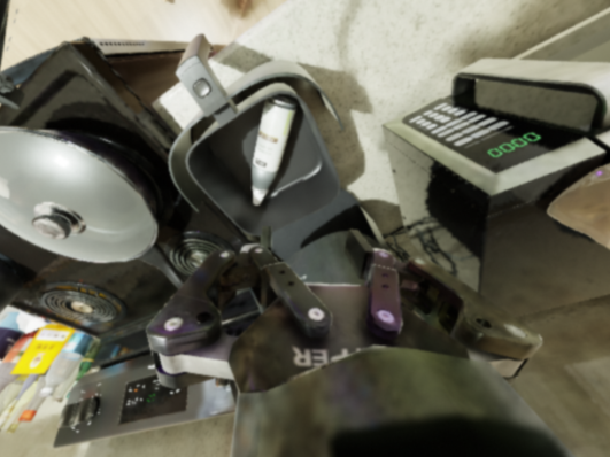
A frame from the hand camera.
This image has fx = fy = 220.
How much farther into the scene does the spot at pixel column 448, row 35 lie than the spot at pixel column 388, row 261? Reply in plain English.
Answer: 9.8 inches more distance.
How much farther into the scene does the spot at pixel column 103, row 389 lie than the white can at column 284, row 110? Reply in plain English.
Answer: 8.5 inches more distance.
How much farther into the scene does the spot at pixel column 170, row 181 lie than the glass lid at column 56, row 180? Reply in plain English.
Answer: 5.0 inches more distance.
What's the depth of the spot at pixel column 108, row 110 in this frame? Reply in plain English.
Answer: Roughly 12.0 inches.
